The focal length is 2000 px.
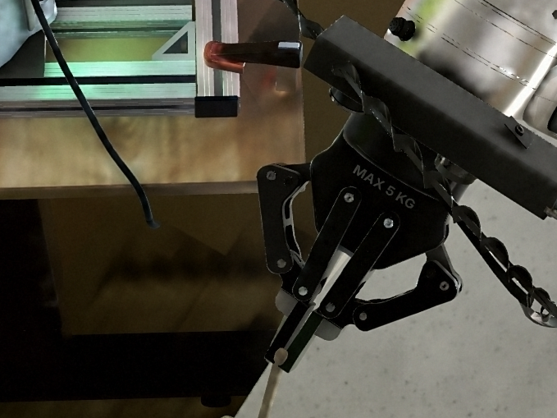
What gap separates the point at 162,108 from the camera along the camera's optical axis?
5.759 ft

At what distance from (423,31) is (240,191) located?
74.3cm

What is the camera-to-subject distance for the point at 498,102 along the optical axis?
1.04 meters

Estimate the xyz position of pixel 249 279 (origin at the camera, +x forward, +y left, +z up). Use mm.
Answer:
(2505, 36, -88)

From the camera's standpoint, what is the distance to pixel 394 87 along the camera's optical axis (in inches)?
38.49

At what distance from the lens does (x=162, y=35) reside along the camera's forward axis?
1.79 meters

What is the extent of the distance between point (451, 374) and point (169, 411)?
3.199 feet

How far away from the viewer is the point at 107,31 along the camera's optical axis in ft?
5.85

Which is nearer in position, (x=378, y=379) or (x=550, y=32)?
(x=550, y=32)

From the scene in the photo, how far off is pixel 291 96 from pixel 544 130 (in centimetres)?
72.2

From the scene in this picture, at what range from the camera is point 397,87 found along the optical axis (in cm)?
97.7

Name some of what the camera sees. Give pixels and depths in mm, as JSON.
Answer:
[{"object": "black cord", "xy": [143, 195], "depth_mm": 1745}]

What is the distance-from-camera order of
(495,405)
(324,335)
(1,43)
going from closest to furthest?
(324,335) → (495,405) → (1,43)

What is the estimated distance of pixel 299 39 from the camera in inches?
70.93

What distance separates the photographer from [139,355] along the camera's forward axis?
2395 mm

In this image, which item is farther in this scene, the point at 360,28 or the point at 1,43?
the point at 1,43

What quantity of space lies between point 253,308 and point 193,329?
0.08 meters

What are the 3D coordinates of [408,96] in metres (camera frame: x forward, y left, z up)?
(0.977, -0.063, 0.055)
